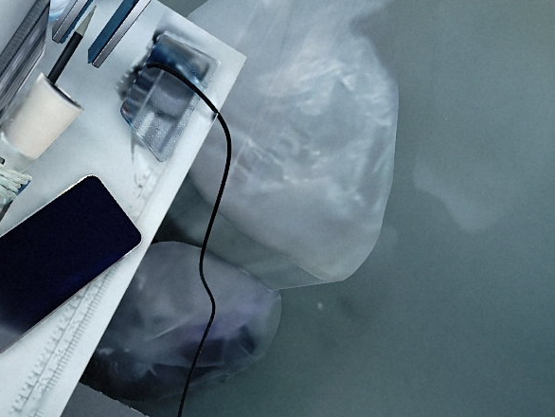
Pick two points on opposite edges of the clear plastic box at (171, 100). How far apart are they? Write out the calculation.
True size ≈ 5.8 cm
Opposite edges: (136, 80), (192, 112)
Apparent size = sqrt((192 - 136)^2 + (112 - 80)^2) = 64 px
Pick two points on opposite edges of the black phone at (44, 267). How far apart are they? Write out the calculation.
True size ≈ 7.6 cm
Opposite edges: (13, 226), (69, 300)
Apparent size = sqrt((69 - 13)^2 + (300 - 226)^2) = 93 px
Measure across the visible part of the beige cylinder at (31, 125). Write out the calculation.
True size ≈ 3.5 cm
Opposite edges: (14, 109), (51, 143)
Apparent size = sqrt((51 - 14)^2 + (143 - 109)^2) = 50 px
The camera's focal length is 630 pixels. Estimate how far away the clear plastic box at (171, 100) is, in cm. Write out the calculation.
Depth = focal length * true size / apparent size = 630 * 5.8 / 64 = 57.1 cm
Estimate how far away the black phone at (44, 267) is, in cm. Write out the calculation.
Depth = focal length * true size / apparent size = 630 * 7.6 / 93 = 51.5 cm
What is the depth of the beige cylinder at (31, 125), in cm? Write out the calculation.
Depth = focal length * true size / apparent size = 630 * 3.5 / 50 = 44.1 cm
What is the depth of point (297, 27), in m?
1.012
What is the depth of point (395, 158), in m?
1.557
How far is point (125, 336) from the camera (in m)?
1.066
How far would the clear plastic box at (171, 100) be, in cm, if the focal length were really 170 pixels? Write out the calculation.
Depth = focal length * true size / apparent size = 170 * 5.8 / 64 = 15.4 cm
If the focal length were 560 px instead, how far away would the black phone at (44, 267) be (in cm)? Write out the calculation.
Depth = focal length * true size / apparent size = 560 * 7.6 / 93 = 45.8 cm
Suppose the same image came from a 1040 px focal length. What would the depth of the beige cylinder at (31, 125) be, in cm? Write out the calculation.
Depth = focal length * true size / apparent size = 1040 * 3.5 / 50 = 72.8 cm
